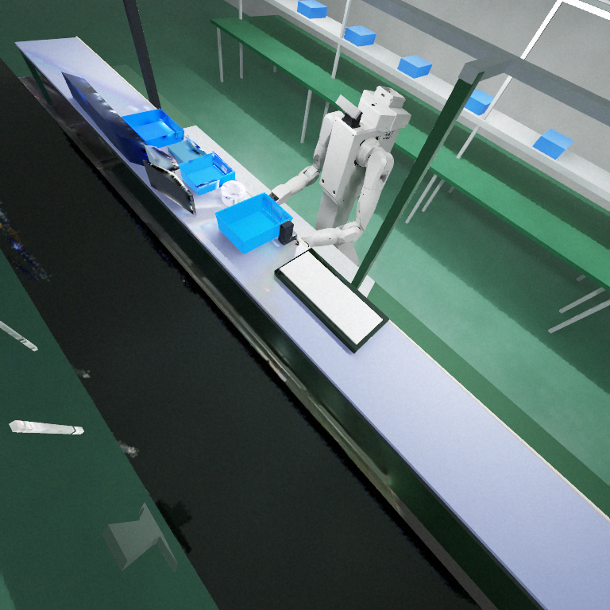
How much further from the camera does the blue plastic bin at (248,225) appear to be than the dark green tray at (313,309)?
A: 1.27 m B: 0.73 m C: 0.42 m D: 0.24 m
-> D: 0.24 m
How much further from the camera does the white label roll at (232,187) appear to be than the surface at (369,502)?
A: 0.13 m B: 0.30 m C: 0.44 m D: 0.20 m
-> B: 0.30 m
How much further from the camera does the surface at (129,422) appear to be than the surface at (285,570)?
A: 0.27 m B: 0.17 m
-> B: 0.17 m
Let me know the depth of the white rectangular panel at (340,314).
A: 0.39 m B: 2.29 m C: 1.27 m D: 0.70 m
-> C: 1.27 m
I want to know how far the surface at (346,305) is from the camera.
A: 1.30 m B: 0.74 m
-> A: 1.30 m
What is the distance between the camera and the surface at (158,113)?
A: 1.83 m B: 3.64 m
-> A: 1.83 m
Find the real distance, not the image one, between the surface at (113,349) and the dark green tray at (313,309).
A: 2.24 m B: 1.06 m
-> B: 1.06 m
